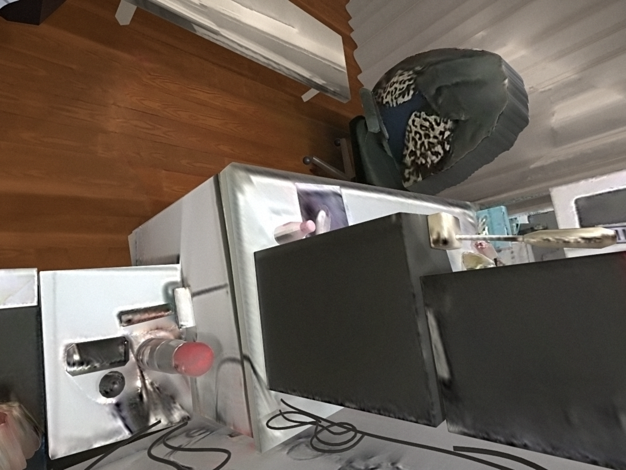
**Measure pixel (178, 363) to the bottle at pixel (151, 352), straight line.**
About 13.6 cm

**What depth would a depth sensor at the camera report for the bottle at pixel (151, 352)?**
About 73.5 cm

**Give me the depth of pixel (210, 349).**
About 65.8 cm

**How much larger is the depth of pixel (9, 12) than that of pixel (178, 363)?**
About 44.8 cm

